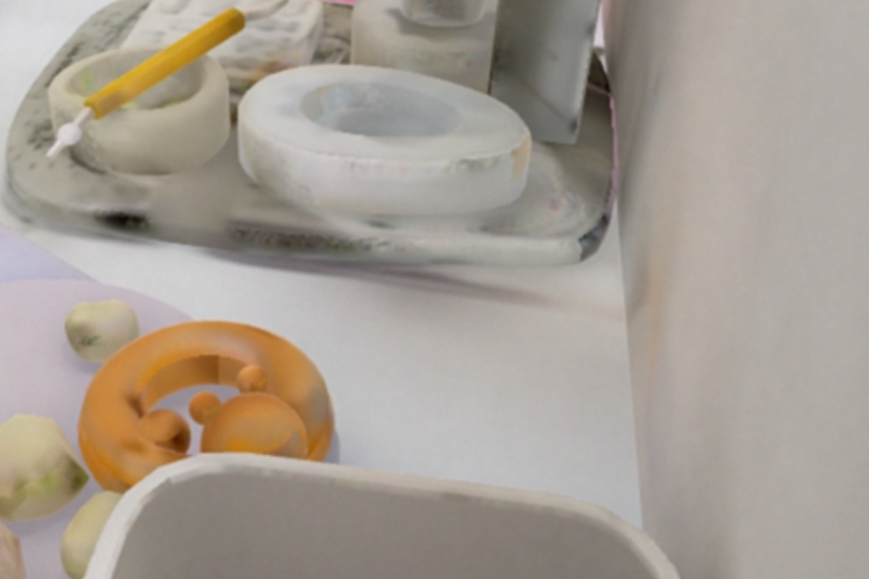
[INFO] longest extent of the round white mold near column 427, row 144 (millimetres): 98
[INFO] distance from the orange ring near column 116, row 394 to the round white mold near column 427, row 144 (millimetres): 148
[INFO] camera-to-round white mold near column 427, row 144 distance (millimetres): 382
